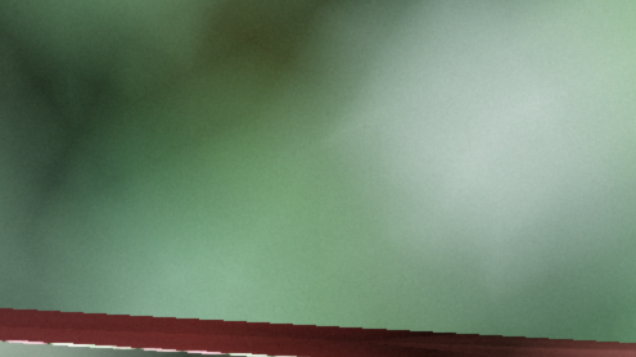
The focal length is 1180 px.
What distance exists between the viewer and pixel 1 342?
16.78 inches

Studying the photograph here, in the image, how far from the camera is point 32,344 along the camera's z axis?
0.425m

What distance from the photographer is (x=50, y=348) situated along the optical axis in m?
0.425

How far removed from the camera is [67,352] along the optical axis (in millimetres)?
424

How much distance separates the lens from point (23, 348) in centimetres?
42.6
